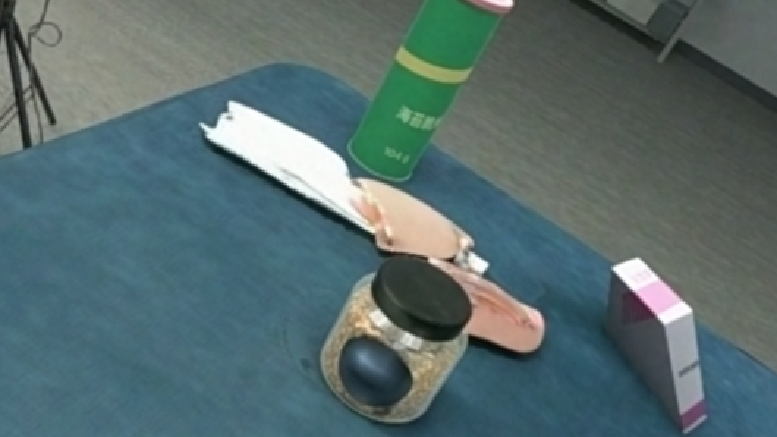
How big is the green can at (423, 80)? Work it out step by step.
Real size ≈ 17.5 cm
Opposite edges: (372, 172), (467, 1)
Size in the image = √((467 − 372)² + (172 − 1)²) = 196 px
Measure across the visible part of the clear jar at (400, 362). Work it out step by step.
Real size ≈ 8.0 cm
Opposite edges: (335, 324), (441, 387)
Size in the image = √((441 − 335)² + (387 − 324)²) = 123 px
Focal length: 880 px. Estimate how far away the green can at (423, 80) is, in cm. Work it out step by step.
Distance = focal length × real size / size in the image = 880 × 17.5 / 196 = 78.6 cm
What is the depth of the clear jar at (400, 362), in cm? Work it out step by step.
Distance = focal length × real size / size in the image = 880 × 8.0 / 123 = 57.2 cm
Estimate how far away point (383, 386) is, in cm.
55.6
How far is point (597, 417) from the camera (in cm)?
69.2
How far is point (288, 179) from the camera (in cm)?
73.6
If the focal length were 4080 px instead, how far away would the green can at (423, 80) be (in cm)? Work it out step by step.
Distance = focal length × real size / size in the image = 4080 × 17.5 / 196 = 364.3 cm
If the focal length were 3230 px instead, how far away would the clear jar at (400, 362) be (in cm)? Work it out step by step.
Distance = focal length × real size / size in the image = 3230 × 8.0 / 123 = 210.1 cm
